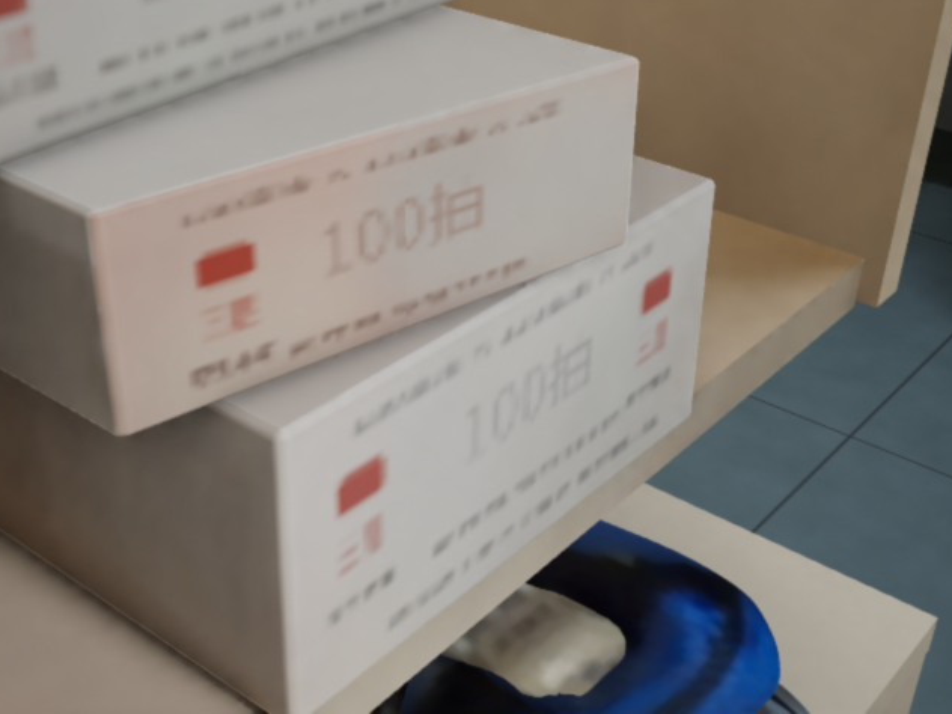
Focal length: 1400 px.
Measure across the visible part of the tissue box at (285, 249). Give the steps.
Real size ~ 6.1 cm
Opposite edges: (229, 81), (322, 360)
Apparent size = sqrt((322 - 229)**2 + (360 - 81)**2) = 294 px
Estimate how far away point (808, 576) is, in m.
0.82
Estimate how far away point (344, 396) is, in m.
0.27
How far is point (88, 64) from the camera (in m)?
0.26
